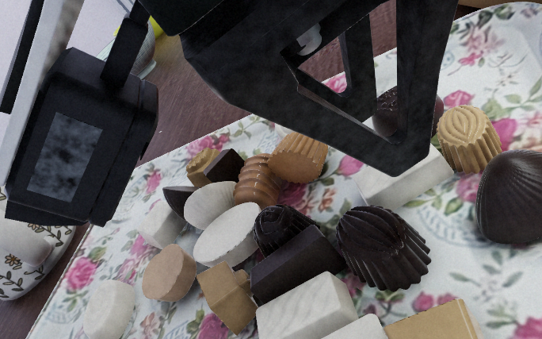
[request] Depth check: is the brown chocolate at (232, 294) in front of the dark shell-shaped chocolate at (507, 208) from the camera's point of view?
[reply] No.
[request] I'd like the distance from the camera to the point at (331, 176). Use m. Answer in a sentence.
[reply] The point at (331, 176) appears at a camera distance of 0.199 m.
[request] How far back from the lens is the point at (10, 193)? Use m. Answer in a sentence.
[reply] The point at (10, 193) lies at roughly 0.112 m from the camera.
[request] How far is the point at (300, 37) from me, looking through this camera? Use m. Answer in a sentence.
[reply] In camera coordinates, the point at (300, 37) has a depth of 0.088 m.
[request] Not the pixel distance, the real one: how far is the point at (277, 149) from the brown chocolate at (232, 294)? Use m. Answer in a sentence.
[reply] From the point at (277, 149) to the brown chocolate at (232, 294) it is 0.076 m.
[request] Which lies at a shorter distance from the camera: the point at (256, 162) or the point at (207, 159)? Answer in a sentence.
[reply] In the comparison between the point at (256, 162) and the point at (207, 159), the closer to the camera is the point at (256, 162).
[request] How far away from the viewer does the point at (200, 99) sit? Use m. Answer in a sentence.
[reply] From where the picture was taken, the point at (200, 99) is about 0.393 m away.
